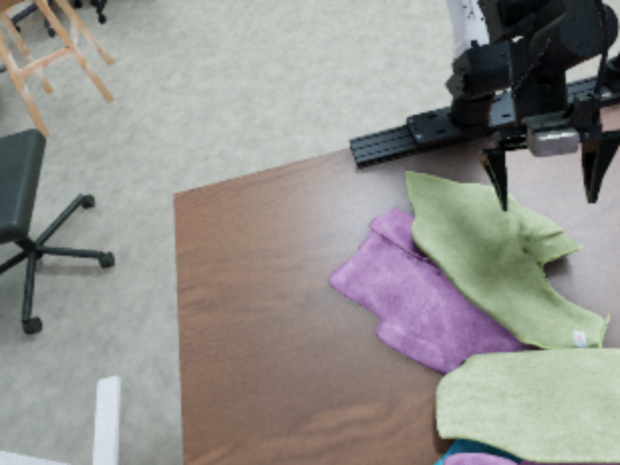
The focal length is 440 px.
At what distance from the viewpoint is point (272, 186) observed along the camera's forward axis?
0.820 meters

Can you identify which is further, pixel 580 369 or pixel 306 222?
pixel 306 222

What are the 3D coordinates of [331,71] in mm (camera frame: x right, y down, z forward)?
(73, -766, 2113)

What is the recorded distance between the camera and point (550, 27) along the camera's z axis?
50.3 cm

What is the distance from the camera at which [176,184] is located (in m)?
1.852

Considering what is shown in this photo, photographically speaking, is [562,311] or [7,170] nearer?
[562,311]

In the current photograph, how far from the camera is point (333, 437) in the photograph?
0.584 m

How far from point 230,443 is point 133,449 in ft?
2.974

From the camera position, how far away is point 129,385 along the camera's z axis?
1399 millimetres

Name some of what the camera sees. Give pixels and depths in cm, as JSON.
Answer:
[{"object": "green cloth", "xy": [610, 403], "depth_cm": 53.5}]

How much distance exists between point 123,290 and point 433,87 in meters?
1.526

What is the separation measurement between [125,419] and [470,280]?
1.186 metres

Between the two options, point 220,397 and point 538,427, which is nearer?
point 538,427

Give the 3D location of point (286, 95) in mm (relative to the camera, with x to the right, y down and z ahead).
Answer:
(-133, -644, 2064)

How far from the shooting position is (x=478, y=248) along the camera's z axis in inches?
27.10

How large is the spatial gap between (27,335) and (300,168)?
4.455ft

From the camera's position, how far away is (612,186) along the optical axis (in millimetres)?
740

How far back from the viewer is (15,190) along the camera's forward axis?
1276 millimetres
